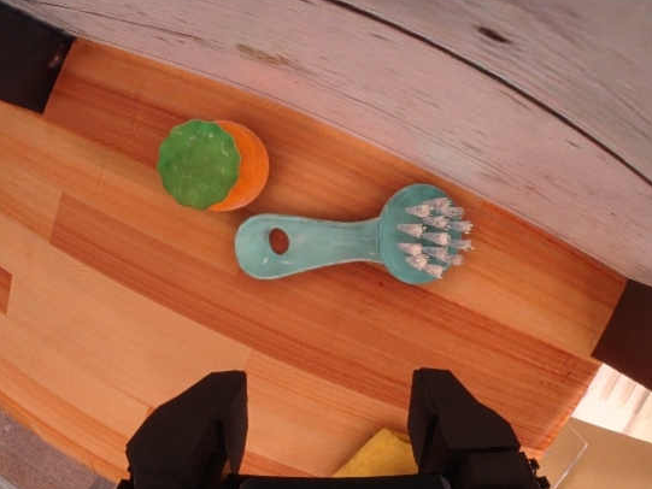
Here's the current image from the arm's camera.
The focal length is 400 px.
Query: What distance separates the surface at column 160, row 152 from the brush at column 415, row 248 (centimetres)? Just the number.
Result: 9.5
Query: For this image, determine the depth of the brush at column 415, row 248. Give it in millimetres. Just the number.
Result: 141
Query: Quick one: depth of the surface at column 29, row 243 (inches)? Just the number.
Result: 7.0
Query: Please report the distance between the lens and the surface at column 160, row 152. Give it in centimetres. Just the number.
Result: 12.7
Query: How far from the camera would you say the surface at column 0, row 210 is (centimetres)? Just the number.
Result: 17.5
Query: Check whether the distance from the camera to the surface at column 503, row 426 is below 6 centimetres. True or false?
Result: False
